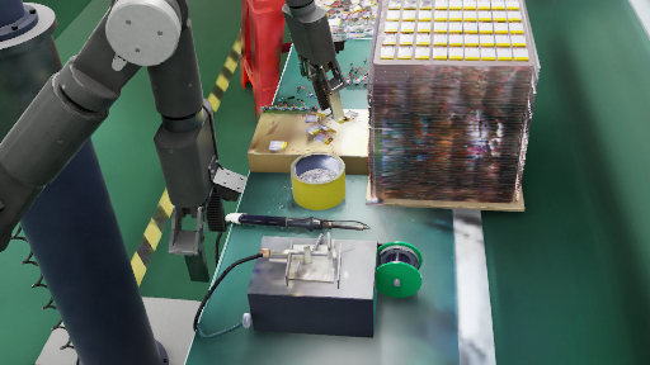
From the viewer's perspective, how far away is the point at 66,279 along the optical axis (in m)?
1.384

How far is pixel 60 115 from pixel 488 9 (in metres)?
0.705

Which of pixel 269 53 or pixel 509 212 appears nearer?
pixel 509 212

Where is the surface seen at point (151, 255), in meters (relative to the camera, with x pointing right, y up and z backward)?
(-0.537, -0.226, -2.112)

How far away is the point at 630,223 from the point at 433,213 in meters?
0.300

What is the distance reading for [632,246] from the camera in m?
1.011

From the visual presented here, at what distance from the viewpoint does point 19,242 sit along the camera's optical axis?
2.190m

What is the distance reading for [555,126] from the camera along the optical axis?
49.81 inches

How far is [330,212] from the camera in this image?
1.094 metres

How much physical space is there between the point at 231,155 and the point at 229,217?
4.759 feet

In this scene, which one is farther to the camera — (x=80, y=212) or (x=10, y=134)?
(x=80, y=212)

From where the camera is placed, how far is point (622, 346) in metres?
0.872

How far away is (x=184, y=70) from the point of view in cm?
63.8

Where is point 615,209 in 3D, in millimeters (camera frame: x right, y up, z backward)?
(458, -43, -1076)

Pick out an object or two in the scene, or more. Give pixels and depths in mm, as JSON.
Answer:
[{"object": "yellow round cup", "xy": [324, 199], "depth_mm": 1085}, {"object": "battery tray", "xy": [378, 64], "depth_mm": 949}, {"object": "dark soldering station", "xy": [287, 285], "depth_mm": 865}]

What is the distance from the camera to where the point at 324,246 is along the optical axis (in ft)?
2.997

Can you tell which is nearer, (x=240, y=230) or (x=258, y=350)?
(x=258, y=350)

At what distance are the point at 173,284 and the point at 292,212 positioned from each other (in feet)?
3.369
